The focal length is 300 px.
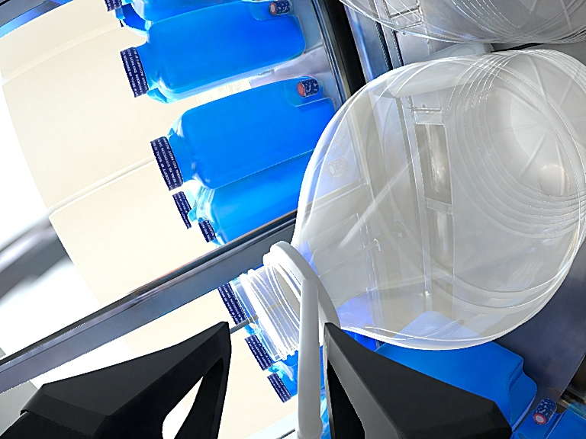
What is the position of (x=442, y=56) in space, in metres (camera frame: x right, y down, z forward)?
(0.208, -0.226, 0.345)

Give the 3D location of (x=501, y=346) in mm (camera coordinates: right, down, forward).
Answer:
(445, 271, 503)

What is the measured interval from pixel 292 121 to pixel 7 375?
837 millimetres

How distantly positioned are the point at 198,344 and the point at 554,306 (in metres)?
0.554

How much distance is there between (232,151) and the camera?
1.966 feet

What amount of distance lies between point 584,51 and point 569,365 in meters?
0.511

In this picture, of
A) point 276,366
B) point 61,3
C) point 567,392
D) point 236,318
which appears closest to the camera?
point 61,3

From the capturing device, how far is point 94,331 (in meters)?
0.446

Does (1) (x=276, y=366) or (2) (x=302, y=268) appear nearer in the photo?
(2) (x=302, y=268)

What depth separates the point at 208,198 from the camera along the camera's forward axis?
665 mm

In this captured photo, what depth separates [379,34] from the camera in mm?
464

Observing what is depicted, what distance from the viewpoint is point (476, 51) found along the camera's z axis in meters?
0.297

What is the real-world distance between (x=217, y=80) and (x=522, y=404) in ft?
3.074

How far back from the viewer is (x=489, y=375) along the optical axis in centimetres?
43.8

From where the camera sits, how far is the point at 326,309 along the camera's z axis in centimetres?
12.3

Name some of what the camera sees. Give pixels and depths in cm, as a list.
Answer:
- large water bottle (390, 234): 11.5 cm

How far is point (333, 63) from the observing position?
55.0cm

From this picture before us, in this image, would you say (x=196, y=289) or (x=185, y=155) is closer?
(x=196, y=289)
